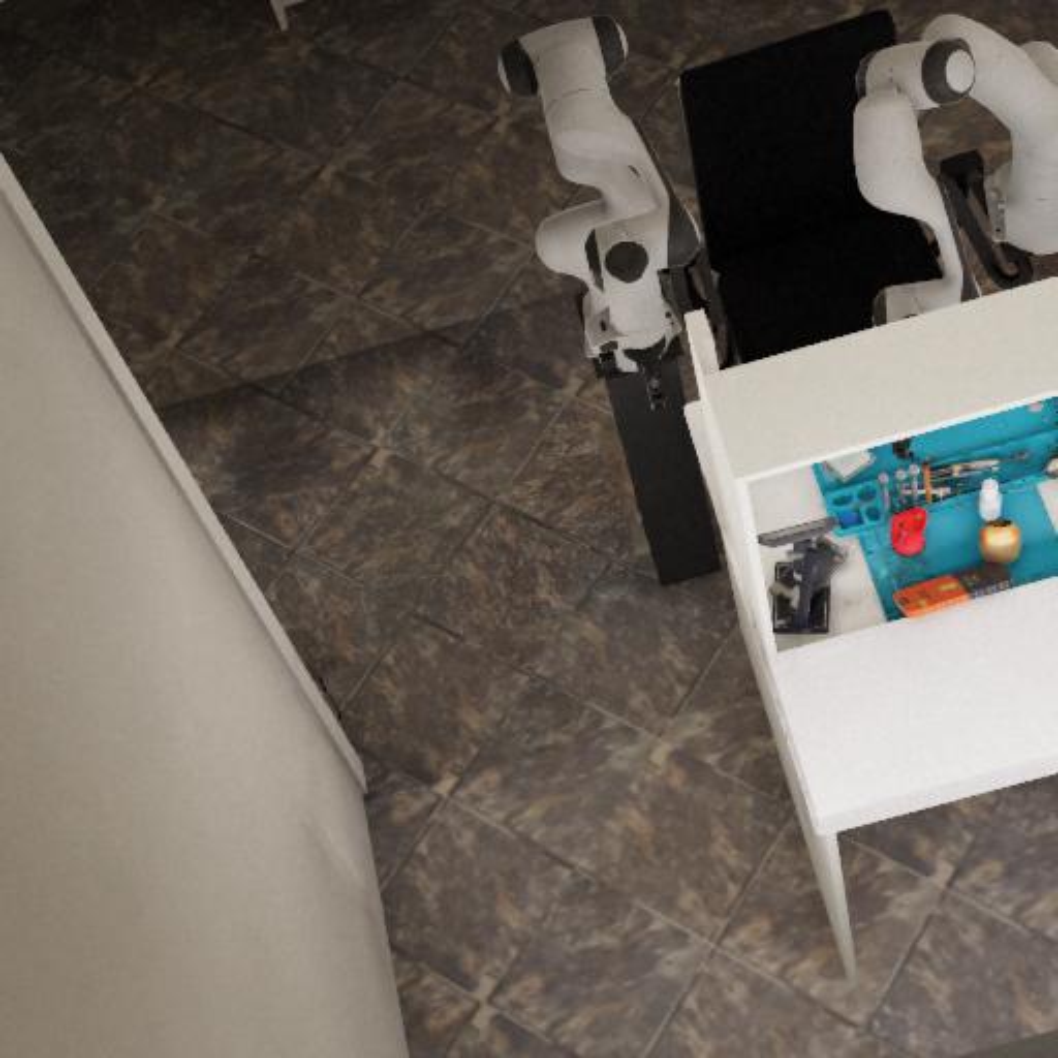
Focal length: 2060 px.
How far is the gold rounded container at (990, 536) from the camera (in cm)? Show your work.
True span ≈ 7.9 cm
Edge pixels: (1000, 519), (1000, 564)
Span in pixels = 564 - 519 = 45 px
Distance from the camera = focal length * true span / span in pixels = 2060 * 7.9 / 45 = 361.6 cm
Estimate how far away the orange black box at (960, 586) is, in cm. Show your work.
True span ≈ 19.2 cm
Edge pixels: (899, 606), (1007, 571)
Span in pixels = sqrt((1007 - 899)^2 + (606 - 571)^2) = 114 px
Distance from the camera = focal length * true span / span in pixels = 2060 * 19.2 / 114 = 346.9 cm
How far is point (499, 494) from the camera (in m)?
4.78
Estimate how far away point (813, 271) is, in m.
4.36
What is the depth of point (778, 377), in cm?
308.4
